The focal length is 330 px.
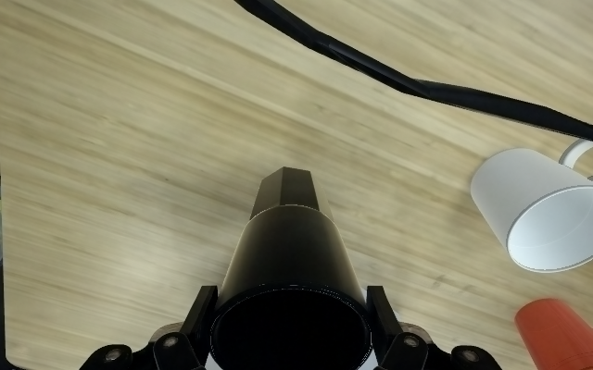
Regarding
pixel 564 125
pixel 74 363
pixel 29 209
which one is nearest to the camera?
pixel 564 125

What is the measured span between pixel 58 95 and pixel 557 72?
1.259ft

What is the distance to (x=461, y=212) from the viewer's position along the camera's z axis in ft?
1.015

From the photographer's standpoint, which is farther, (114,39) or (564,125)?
(114,39)

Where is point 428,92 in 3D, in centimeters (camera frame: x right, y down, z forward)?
(3.4, -2.4, 8.4)

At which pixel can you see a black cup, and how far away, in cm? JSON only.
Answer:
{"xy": [275, 279], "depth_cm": 13.4}

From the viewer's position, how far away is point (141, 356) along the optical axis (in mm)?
122

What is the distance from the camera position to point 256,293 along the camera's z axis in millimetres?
133

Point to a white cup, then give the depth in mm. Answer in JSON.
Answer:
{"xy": [557, 231], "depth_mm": 261}

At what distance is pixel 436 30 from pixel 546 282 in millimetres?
296

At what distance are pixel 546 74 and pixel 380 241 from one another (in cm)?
19.2

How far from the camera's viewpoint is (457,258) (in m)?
0.338

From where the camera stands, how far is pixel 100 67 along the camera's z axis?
0.250m

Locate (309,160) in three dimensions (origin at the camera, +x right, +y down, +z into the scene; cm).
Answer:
(1.2, -2.1, 28.6)

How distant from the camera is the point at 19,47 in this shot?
24.5 cm

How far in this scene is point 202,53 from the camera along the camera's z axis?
0.244m

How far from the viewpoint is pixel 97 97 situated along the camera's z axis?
26.2 cm

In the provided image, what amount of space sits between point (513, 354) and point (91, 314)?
0.523 meters
